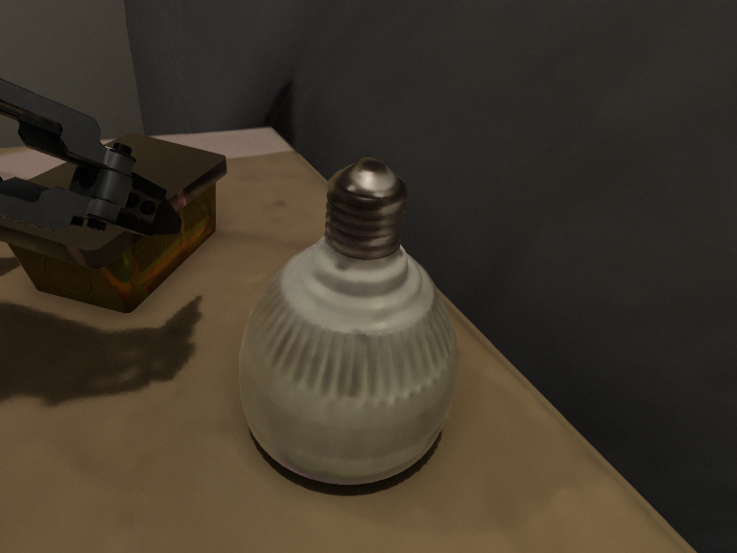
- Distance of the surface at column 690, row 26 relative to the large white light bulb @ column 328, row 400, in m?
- 0.194 m
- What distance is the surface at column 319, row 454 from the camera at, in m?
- 0.156 m
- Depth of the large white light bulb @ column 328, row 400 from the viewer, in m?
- 0.146 m
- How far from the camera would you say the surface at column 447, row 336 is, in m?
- 0.167 m
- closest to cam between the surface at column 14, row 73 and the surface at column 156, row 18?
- The surface at column 156, row 18
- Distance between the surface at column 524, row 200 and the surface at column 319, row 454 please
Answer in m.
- 0.179 m
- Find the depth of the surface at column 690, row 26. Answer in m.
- 0.174 m
